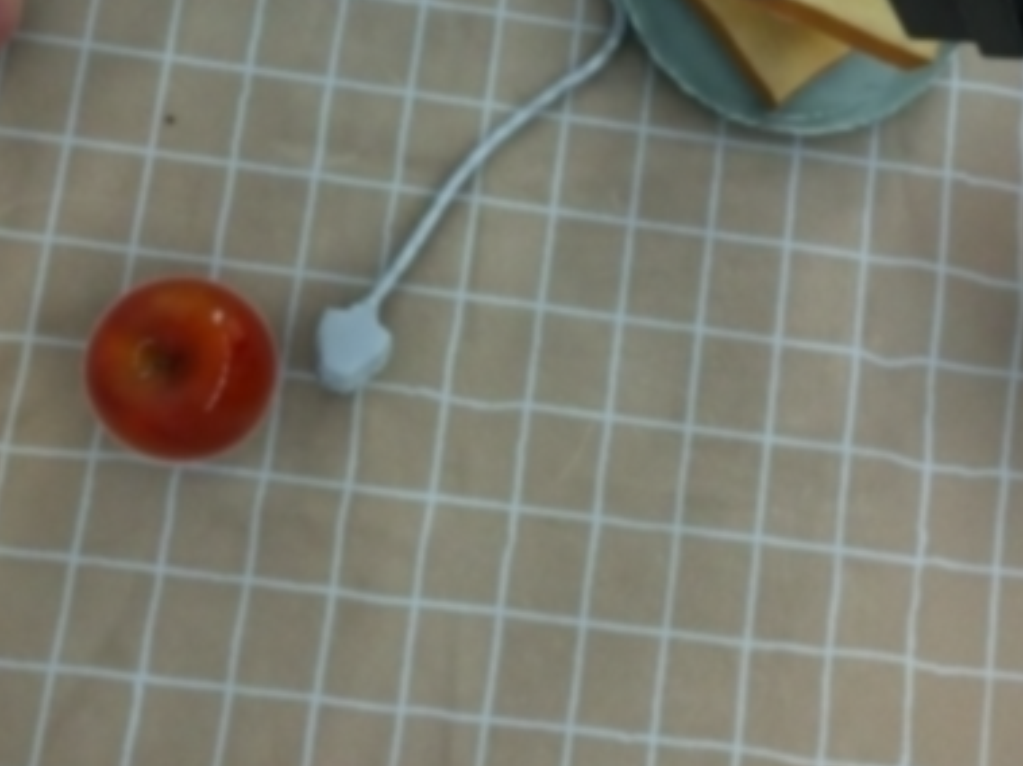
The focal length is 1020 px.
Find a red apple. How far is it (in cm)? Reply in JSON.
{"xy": [171, 395], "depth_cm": 40.5}
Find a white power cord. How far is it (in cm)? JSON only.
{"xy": [349, 351], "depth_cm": 44.5}
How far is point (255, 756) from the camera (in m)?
0.456
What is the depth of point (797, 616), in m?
0.481
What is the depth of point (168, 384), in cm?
40.8
